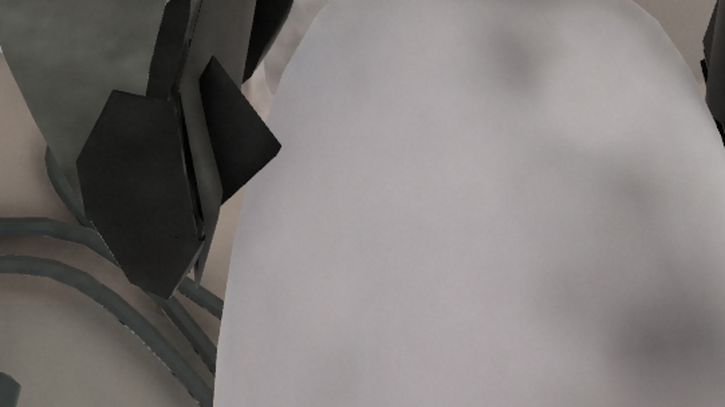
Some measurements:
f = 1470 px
Judging by eye, the spot at (467, 315) is 138 mm from the camera.
A straight line from the spot at (484, 44) to the spot at (563, 109) would be 13 mm long.
The estimated depth of the spot at (554, 172) from the camera is 148 mm.
